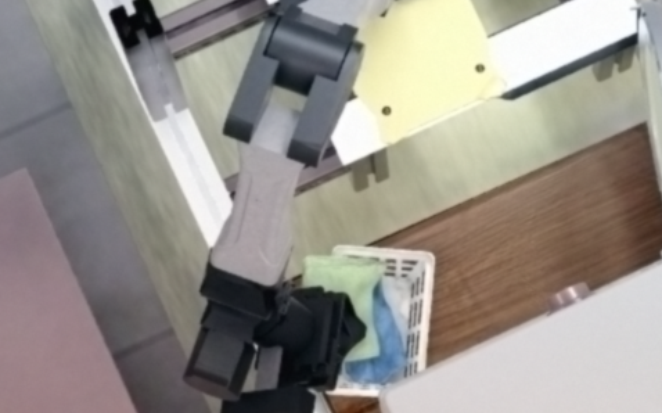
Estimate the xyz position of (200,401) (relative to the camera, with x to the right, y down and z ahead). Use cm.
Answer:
(-15.7, 23.3, 500.2)

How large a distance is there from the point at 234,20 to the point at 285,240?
0.390 m

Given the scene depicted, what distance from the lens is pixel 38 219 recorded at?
4296mm

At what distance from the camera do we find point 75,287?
428.3 centimetres

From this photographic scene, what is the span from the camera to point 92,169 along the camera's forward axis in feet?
16.581

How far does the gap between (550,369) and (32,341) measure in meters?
0.806

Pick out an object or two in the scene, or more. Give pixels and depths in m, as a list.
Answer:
- white basket [395,291]: 4.137 m

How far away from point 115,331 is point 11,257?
2.425 feet

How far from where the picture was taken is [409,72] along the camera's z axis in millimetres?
4073

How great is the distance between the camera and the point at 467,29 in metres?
4.079

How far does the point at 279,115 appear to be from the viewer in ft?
12.232

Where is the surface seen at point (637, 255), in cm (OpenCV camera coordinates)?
(30.3, 4.9, 413.8)

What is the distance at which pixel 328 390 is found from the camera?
157.22 inches

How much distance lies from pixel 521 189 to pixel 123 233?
99.0cm

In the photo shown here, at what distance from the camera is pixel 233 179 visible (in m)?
4.127
